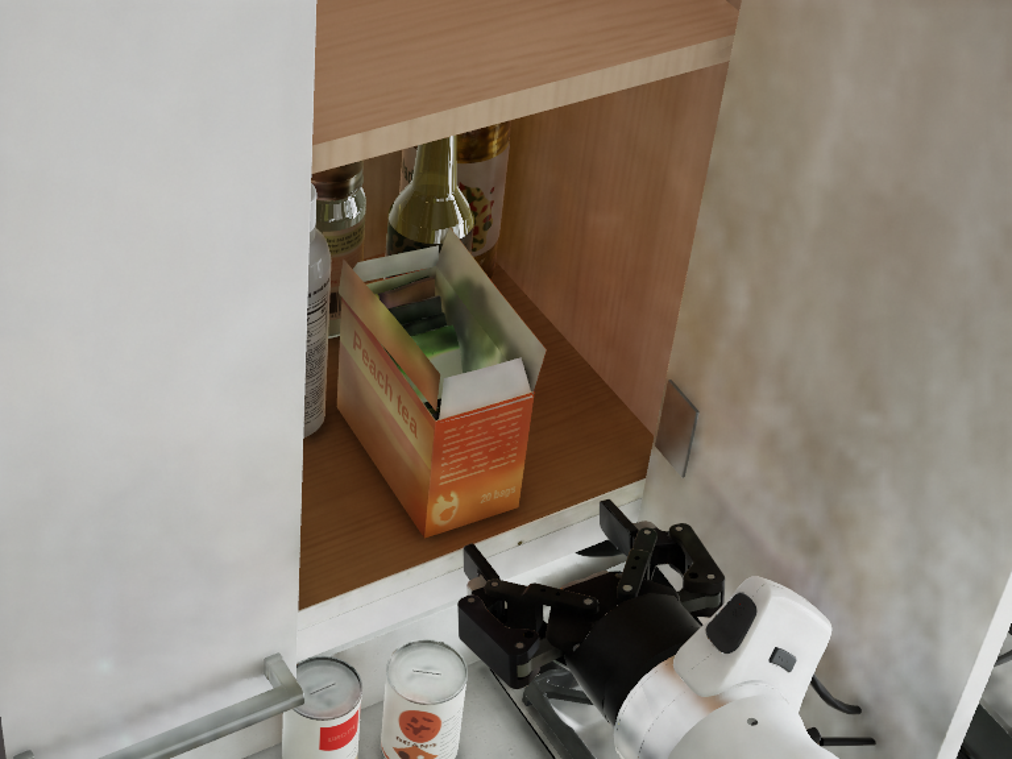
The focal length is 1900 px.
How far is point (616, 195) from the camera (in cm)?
129.6
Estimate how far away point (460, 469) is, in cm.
122.4
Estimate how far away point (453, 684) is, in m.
1.727
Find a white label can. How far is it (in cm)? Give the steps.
Pixel: (422, 689)
Opposite edges: (384, 697), (463, 703)
Span in pixels = sqrt((463 - 384)^2 + (703 - 697)^2) = 79 px
Physical span: about 7.2 cm
Depth = focal length * physical span / span in pixels = 1900 * 7.2 / 79 = 173.2 cm
